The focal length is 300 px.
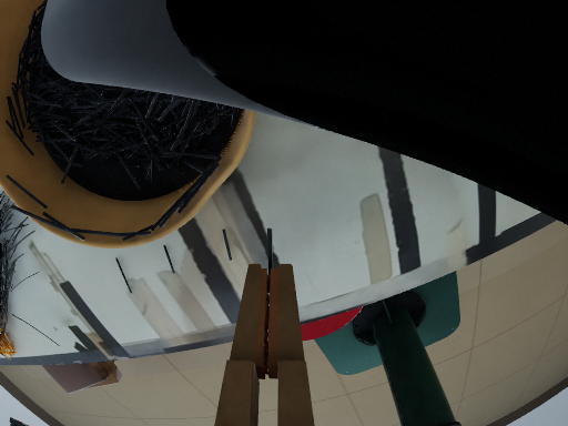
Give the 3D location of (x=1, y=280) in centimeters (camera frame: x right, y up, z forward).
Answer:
(-25.8, -6.1, 17.8)

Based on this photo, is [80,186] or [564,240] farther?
[564,240]

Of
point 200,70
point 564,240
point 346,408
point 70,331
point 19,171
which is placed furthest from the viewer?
point 346,408

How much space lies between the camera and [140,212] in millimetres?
134

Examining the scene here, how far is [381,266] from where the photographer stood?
17.7 centimetres

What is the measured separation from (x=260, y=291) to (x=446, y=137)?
69mm

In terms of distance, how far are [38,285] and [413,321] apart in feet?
2.999

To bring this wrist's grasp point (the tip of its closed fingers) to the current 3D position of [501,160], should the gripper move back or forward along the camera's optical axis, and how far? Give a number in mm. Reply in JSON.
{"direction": "back", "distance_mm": 63}

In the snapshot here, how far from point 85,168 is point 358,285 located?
17.9cm

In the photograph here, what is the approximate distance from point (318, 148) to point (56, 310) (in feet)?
0.826

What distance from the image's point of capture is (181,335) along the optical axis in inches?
7.94

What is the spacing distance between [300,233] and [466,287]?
1.348 metres

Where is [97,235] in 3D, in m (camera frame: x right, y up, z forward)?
(-0.085, -0.010, 0.116)

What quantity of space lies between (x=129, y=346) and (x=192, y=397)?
5.578 ft

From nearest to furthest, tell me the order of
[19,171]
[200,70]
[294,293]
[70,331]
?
[200,70] → [294,293] → [19,171] → [70,331]

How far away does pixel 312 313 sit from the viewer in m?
0.192

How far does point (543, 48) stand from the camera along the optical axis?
0.093ft

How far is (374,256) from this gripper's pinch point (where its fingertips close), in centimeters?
9.4

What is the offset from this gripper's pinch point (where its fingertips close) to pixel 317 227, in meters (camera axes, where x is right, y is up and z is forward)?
(0.023, 0.014, 0.062)

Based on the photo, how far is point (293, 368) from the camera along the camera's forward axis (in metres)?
0.066

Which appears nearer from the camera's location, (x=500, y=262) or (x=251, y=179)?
(x=251, y=179)

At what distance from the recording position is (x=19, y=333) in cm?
21.7

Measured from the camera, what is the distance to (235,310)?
190 mm

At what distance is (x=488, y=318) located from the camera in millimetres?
1283

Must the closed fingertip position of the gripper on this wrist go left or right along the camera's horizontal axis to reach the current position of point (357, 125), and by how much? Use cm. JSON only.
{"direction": "right", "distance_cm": 1.7}

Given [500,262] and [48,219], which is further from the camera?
[500,262]

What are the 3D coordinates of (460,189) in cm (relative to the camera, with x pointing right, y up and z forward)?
(10.6, 1.4, 15.5)
